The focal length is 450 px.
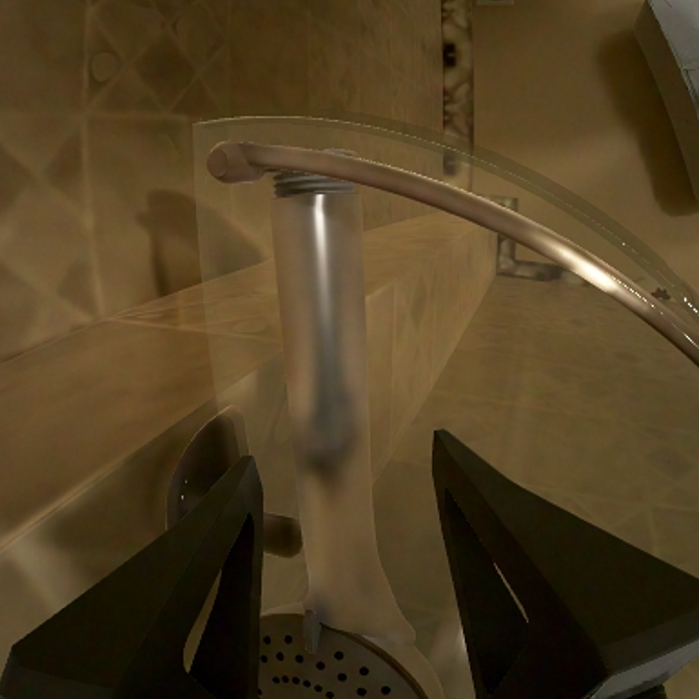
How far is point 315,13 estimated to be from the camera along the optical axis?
17.00 inches

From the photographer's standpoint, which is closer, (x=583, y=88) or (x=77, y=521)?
(x=77, y=521)

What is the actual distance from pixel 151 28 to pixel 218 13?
0.277 ft

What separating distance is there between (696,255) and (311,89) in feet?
3.348

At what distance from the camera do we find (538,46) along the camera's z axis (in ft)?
2.861

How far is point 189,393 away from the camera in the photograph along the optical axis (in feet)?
0.542

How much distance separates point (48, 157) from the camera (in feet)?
0.678

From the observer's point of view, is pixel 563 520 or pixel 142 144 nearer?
pixel 563 520

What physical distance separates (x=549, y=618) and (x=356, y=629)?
0.108 metres

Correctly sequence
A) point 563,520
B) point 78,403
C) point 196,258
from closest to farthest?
point 563,520
point 78,403
point 196,258

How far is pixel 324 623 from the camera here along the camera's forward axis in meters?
0.134

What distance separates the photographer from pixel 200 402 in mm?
158

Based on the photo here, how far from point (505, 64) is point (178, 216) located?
3.316 ft

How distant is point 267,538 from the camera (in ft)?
0.458

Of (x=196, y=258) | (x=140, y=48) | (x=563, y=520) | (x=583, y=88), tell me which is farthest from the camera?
(x=583, y=88)

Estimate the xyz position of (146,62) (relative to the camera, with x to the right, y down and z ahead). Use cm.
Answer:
(-14.6, -20.6, 25.3)

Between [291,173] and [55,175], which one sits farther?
[55,175]

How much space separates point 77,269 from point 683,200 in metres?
1.219

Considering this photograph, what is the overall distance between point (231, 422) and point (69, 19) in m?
0.268

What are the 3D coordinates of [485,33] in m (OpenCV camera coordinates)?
(0.346, -0.810, 0.911)

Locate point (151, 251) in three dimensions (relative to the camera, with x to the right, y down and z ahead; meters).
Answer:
(-0.145, -0.072, 0.302)

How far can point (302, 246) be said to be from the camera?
0.312 ft

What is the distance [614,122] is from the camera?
2.846 ft
